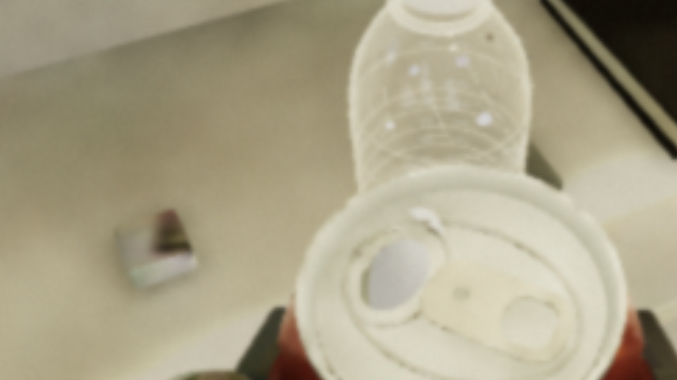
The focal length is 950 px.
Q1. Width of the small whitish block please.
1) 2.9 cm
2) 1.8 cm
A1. 1

